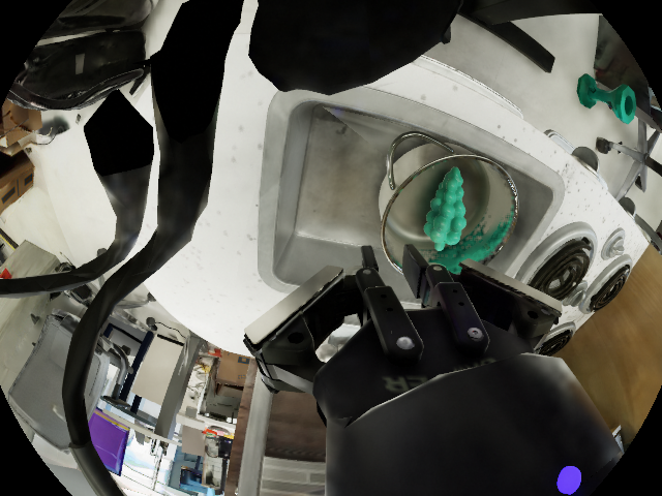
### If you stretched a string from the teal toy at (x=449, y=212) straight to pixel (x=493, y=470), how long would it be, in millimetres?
about 212 millimeters

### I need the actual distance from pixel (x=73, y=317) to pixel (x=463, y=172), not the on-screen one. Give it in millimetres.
about 1514 millimeters

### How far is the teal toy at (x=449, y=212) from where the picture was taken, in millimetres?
about 204 millimeters

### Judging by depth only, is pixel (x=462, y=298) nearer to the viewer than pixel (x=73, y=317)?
yes

